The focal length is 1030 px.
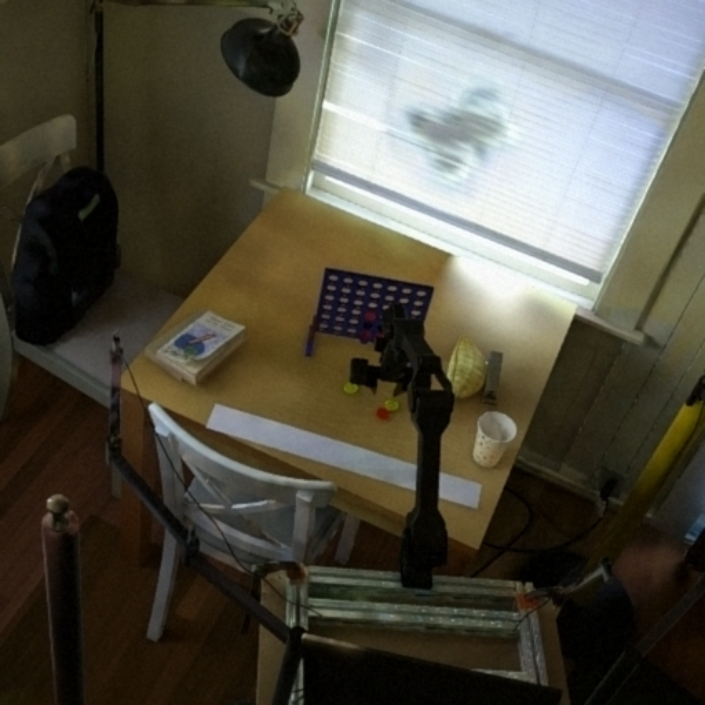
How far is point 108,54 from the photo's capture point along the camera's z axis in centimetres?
296.3

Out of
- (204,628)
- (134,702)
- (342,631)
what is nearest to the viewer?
(342,631)

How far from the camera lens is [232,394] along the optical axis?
7.848ft

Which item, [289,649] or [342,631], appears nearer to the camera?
[289,649]

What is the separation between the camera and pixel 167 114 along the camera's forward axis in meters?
3.02

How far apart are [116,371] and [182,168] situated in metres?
1.40

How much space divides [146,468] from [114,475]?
410 mm

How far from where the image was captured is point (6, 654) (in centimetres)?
264.6

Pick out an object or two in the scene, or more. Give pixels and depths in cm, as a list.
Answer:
- yellow plaid pouch (467,355): 254.6 cm
- white speckled paper cup (496,424): 236.1 cm
- white strip (245,427): 233.0 cm
- grey stapler (493,369): 251.9 cm
- blue board (393,282): 239.6 cm
- backpack (65,274): 262.9 cm

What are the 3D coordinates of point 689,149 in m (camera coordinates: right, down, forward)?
(0.799, -0.482, 2.440)

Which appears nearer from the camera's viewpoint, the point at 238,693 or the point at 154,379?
the point at 154,379

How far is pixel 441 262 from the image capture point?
2.85m

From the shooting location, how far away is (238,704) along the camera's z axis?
253.3 cm

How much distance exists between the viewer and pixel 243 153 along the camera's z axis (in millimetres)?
3010

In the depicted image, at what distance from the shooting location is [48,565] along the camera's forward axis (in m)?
1.11

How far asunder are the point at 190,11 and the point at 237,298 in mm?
806

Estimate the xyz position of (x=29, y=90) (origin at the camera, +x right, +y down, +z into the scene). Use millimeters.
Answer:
(-886, -720, 2822)

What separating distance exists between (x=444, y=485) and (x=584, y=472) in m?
1.11
